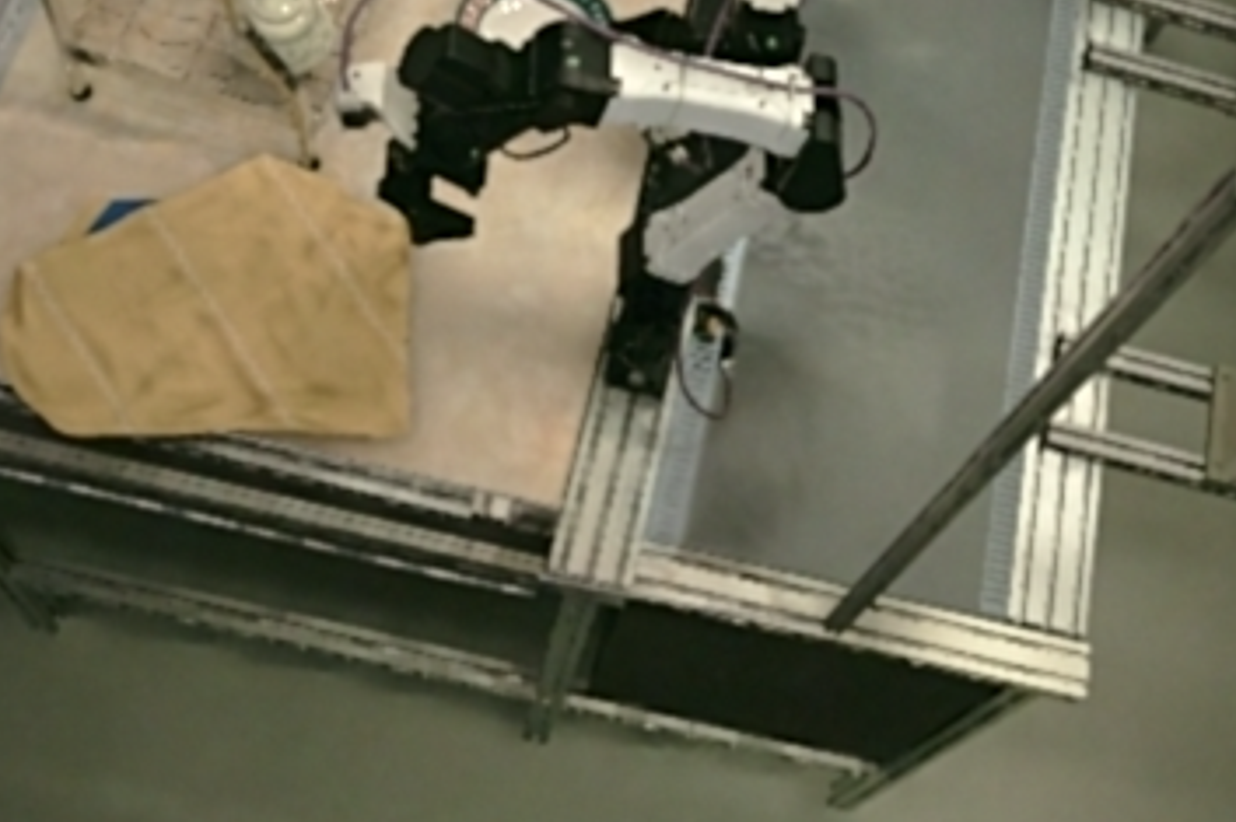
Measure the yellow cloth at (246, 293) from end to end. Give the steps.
Physical size ≈ 40.7 cm
Edge pixels: (7, 291), (409, 296)
Size in pixels = sqrt((409 - 7)^2 + (296 - 291)^2) = 402 px
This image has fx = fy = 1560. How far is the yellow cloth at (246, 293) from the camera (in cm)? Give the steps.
Distance = focal length * physical size / size in pixels = 1560 * 40.7 / 402 = 157.9 cm
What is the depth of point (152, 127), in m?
1.732
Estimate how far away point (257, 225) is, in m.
1.691
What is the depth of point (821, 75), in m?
1.369
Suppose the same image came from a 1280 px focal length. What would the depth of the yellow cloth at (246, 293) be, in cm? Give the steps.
Distance = focal length * physical size / size in pixels = 1280 * 40.7 / 402 = 129.6 cm
